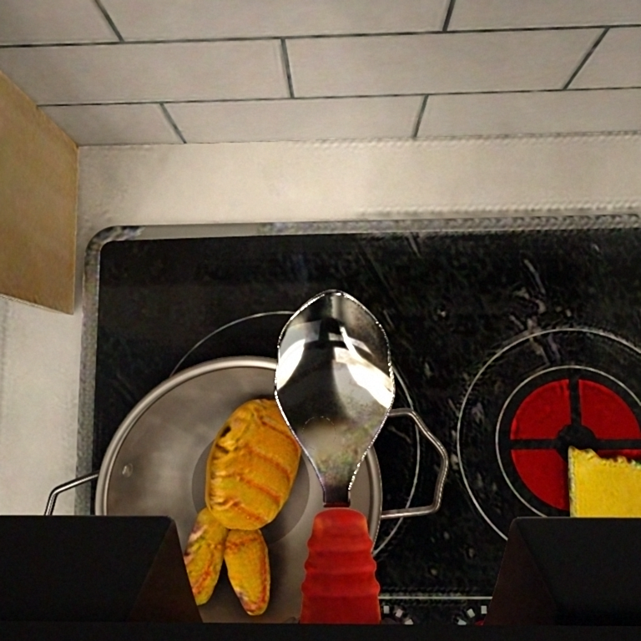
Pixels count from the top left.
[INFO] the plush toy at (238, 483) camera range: 8.3 inches
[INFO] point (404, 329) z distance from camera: 9.4 inches
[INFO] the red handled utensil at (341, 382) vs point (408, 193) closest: the red handled utensil at (341, 382)
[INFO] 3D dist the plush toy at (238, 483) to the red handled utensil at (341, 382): 2.9 inches
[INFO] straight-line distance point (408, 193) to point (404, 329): 2.3 inches
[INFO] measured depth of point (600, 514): 8.8 inches
